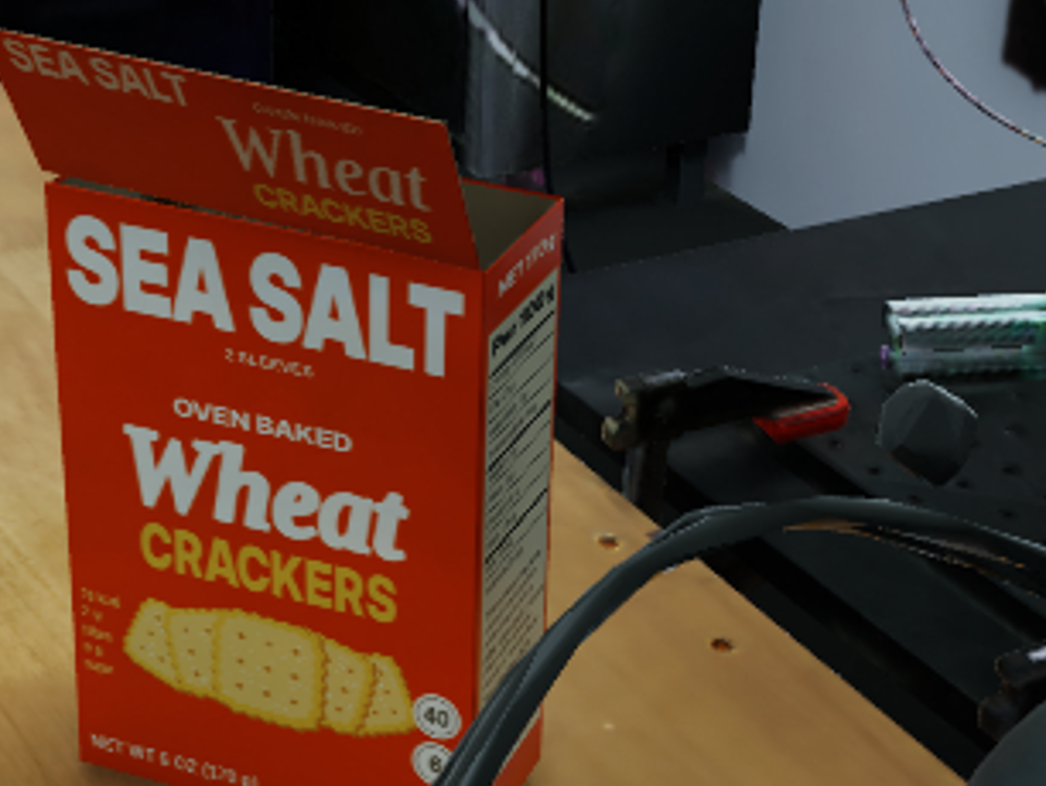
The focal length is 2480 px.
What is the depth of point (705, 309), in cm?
113.3
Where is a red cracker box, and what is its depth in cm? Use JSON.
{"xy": [343, 579], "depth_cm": 72.2}
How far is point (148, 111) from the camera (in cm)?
65.2
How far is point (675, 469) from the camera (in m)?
0.996
